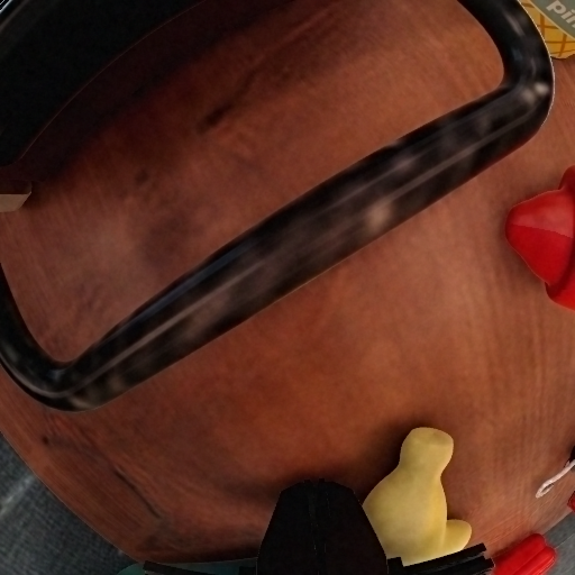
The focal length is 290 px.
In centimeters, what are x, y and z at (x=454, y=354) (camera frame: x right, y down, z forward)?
(5.0, 2.0, 7.7)

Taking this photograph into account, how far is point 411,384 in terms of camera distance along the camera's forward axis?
0.260ft

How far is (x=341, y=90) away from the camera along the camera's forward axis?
0.203ft

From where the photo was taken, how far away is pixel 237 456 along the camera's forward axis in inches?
3.34

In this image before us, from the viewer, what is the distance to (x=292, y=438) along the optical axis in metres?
0.083

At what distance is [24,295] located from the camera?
0.073m

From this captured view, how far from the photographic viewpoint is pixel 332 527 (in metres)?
0.062

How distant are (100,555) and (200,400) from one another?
6.14 inches

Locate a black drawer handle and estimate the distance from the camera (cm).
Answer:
(386, 180), 2.5 cm

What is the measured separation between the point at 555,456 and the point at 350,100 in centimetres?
19.2

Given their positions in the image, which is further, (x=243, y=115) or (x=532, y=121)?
(x=243, y=115)

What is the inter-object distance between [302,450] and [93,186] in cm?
10.1

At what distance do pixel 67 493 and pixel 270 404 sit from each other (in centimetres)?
13.4

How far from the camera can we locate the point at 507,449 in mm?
88

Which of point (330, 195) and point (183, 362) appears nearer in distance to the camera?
point (330, 195)

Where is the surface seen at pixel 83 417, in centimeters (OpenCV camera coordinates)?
(-7.5, 4.8, 8.3)

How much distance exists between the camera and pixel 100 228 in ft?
0.227

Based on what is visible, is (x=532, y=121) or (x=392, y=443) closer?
(x=532, y=121)
